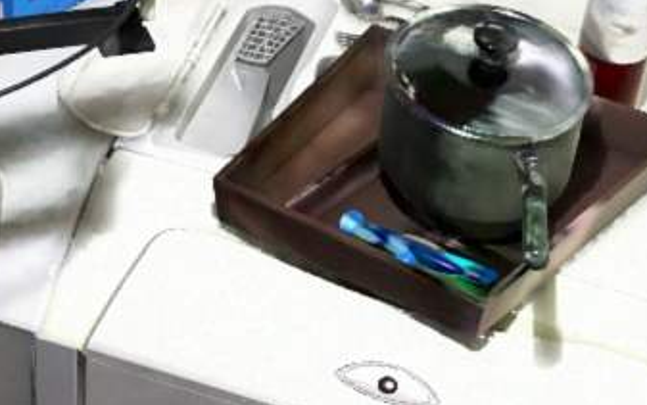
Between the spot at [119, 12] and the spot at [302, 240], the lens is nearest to the spot at [119, 12].
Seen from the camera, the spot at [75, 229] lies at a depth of 2.1 meters.
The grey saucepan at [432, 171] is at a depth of 2.0 meters.
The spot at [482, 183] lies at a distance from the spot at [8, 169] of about 0.5 meters.
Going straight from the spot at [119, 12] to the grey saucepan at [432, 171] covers 0.4 meters.
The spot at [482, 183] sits 2.0 meters from the camera.
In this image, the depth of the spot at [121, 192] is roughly 2.1 meters.
